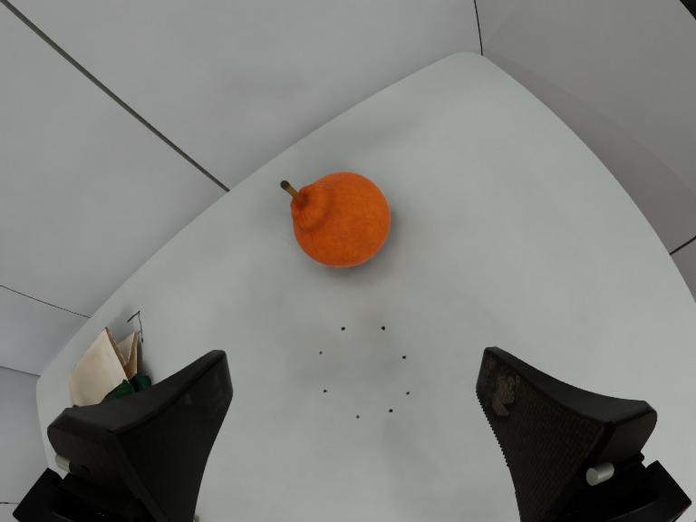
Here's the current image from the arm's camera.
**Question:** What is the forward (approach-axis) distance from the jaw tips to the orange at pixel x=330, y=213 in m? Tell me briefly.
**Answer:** 0.128 m forward.

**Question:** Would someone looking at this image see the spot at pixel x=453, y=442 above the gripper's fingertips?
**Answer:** No.

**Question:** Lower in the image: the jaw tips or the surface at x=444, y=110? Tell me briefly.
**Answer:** In the image, the jaw tips appear lower than the surface at x=444, y=110.

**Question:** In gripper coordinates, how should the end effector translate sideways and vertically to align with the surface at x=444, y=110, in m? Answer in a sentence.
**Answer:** Move 0.103 m right and 0.149 m up.

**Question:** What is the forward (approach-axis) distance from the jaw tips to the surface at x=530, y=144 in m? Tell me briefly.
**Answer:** 0.179 m forward.

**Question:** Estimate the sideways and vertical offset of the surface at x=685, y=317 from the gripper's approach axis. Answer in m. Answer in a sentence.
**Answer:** Go 0.297 m right and 0.019 m down.

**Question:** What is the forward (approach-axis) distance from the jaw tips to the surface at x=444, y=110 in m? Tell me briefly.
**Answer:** 0.235 m forward.

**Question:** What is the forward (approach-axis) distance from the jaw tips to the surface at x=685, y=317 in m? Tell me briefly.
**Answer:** 0.040 m forward.

